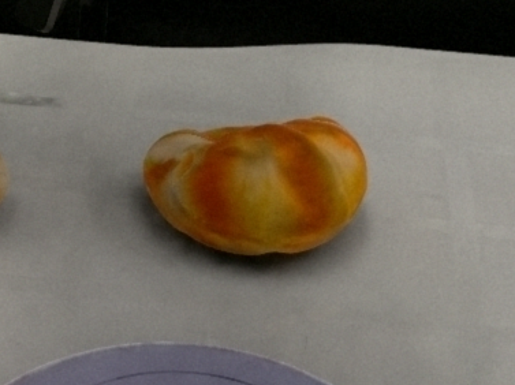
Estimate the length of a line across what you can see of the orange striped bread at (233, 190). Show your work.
True size ≈ 10.2 cm
Opposite edges: (153, 199), (367, 177)
Apparent size = √((367 − 153)² + (199 − 177)²) = 215 px
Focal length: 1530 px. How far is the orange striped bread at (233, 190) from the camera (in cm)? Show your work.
Depth = focal length × true size / apparent size = 1530 × 10.2 / 215 = 72.6 cm
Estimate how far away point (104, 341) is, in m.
0.644
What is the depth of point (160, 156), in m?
0.733
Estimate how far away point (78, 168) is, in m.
0.777
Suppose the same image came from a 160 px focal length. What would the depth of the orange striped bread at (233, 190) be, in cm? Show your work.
Depth = focal length × true size / apparent size = 160 × 10.2 / 215 = 7.6 cm
